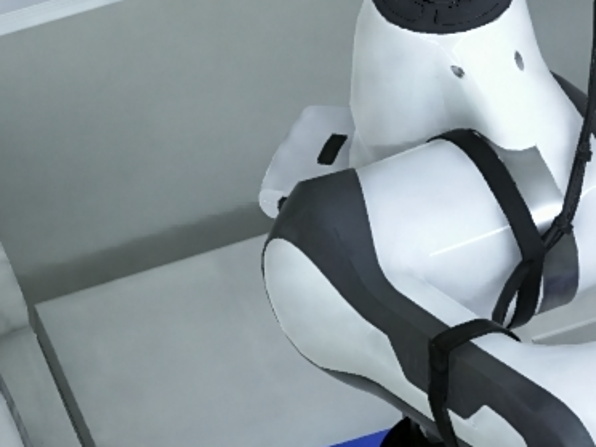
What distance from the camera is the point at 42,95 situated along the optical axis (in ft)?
8.983

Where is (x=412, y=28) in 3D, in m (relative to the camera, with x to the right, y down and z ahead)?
(0.054, -0.092, 1.986)

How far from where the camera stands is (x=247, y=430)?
251.9 centimetres

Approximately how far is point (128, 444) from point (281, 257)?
22.47 inches

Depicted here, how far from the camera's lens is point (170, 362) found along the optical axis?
8.371ft

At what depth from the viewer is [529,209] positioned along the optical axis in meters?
1.963

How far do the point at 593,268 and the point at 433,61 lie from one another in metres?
0.123

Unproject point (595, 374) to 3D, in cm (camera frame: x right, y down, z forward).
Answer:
(12.9, 6.5, 182.5)

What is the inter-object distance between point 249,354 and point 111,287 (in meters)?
0.100

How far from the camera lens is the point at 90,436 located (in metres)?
2.520

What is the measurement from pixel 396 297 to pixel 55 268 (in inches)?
38.88

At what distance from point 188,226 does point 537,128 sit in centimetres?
93.7

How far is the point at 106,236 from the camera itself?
287.0cm

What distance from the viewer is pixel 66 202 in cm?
282.8

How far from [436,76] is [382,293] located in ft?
0.431

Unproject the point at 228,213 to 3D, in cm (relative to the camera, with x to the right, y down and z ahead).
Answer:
(-4.8, -0.7, 290.0)

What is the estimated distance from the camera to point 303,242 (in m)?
1.950

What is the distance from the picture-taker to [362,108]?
2.042 metres
